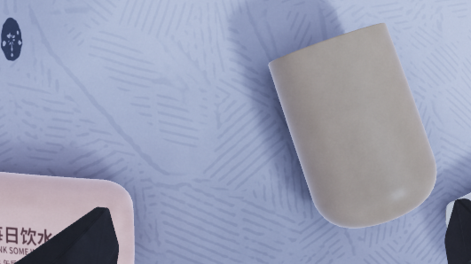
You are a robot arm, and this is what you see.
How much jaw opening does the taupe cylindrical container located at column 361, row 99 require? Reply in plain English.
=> Something like 0.072m.
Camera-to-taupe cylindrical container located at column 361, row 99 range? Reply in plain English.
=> Estimated at 0.263m.
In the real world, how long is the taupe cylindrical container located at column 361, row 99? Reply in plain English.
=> It measures roughly 0.104m.
